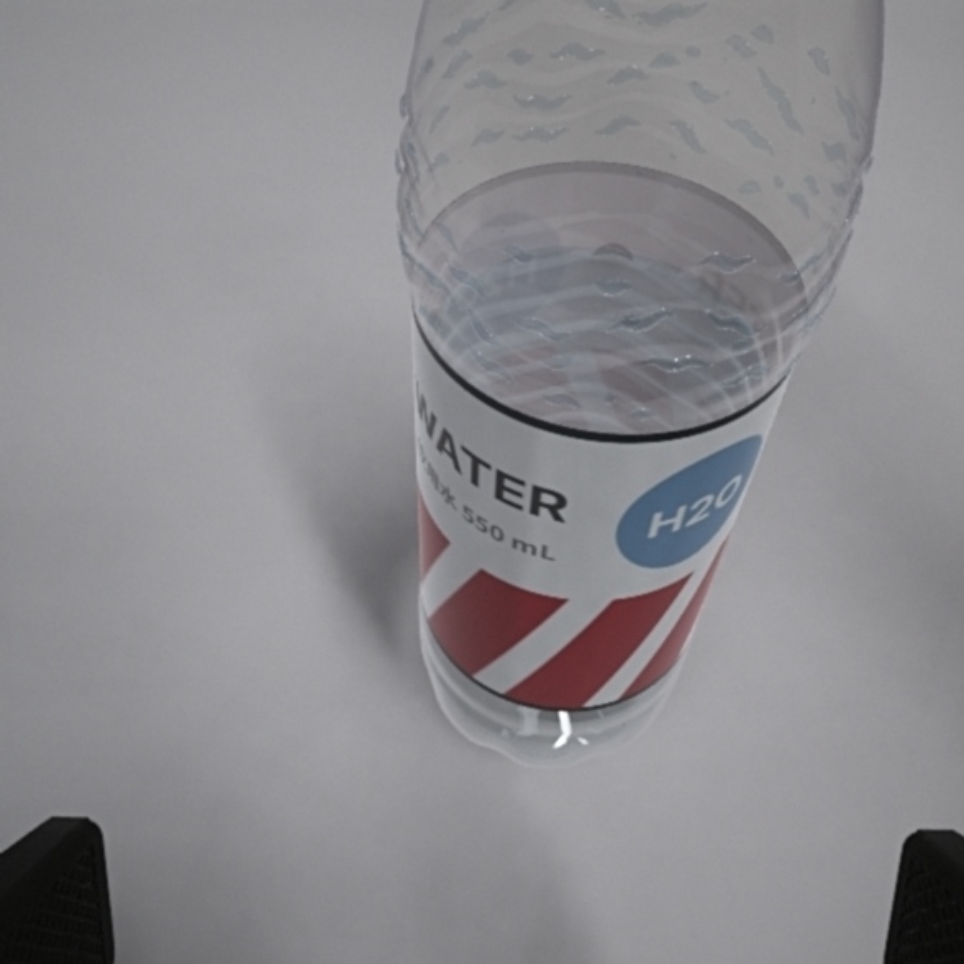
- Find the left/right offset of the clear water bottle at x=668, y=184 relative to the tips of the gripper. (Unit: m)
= right by 0.019
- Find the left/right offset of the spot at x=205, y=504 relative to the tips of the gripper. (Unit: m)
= left by 0.084
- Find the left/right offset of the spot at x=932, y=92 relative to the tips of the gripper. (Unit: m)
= right by 0.179
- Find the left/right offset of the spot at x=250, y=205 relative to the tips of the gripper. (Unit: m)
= left by 0.090
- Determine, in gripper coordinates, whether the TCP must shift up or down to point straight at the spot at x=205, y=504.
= down
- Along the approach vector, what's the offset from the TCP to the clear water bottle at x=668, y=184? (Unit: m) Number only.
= 0.021
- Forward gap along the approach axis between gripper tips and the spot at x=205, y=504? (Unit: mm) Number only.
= 180
